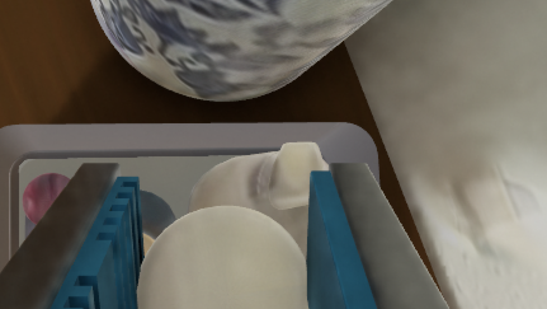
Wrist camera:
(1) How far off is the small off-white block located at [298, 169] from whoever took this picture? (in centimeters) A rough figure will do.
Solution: That's 16 centimeters.
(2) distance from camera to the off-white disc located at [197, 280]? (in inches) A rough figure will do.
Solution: Roughly 4 inches from the viewpoint.
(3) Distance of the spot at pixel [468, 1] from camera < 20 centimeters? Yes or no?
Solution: Yes.
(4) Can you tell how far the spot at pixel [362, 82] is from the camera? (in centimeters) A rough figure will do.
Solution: The spot at pixel [362, 82] sits about 20 centimeters away.
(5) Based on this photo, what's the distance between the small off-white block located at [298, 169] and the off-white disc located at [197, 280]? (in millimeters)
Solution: It comes to 68 millimeters.
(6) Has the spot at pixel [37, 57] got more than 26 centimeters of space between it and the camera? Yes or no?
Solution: No.
